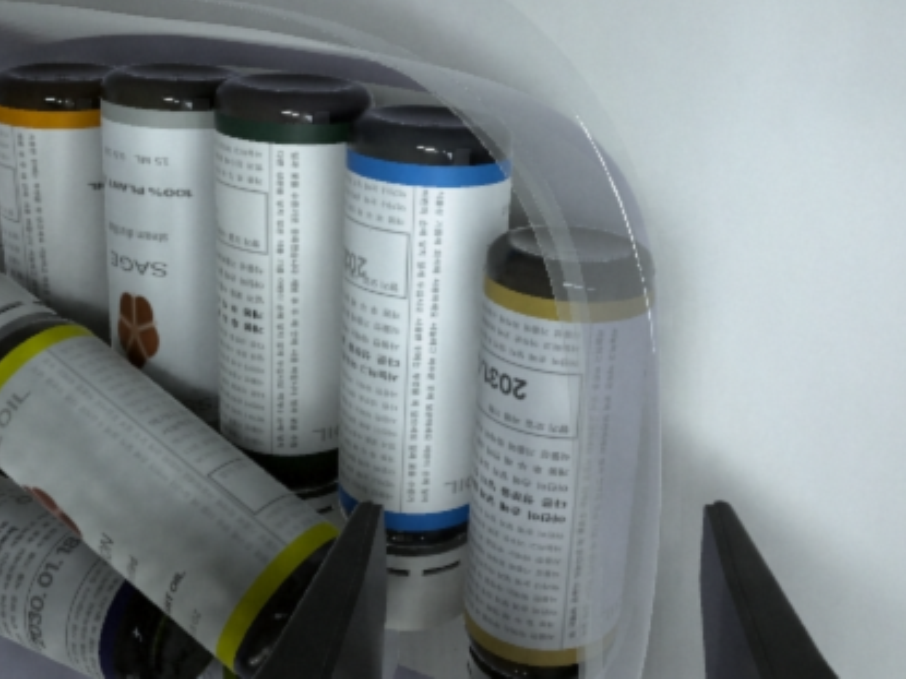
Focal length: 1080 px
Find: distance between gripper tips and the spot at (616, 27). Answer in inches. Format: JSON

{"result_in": 2.8}

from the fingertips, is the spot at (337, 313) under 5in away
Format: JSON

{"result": true}

